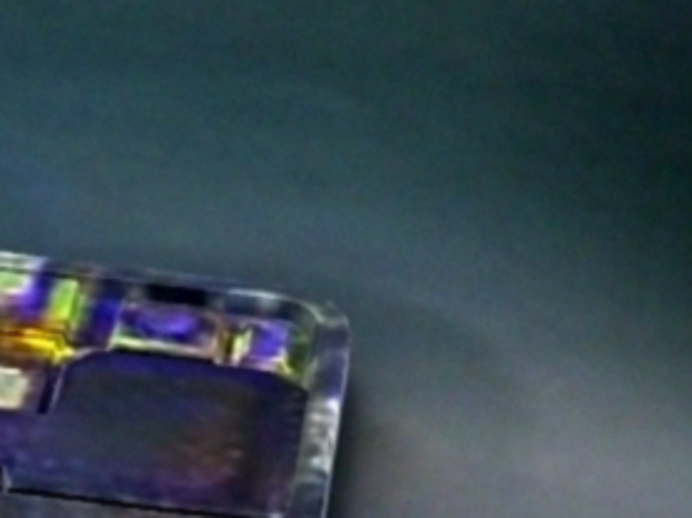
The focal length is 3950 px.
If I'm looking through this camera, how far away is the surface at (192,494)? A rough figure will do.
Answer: approx. 15 in
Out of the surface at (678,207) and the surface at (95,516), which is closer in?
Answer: the surface at (95,516)
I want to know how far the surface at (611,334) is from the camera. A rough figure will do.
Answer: approx. 16 in
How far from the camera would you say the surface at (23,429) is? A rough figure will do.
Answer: approx. 15 in
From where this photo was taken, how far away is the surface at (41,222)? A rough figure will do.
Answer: approx. 17 in
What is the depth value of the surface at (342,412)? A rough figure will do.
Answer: approx. 16 in
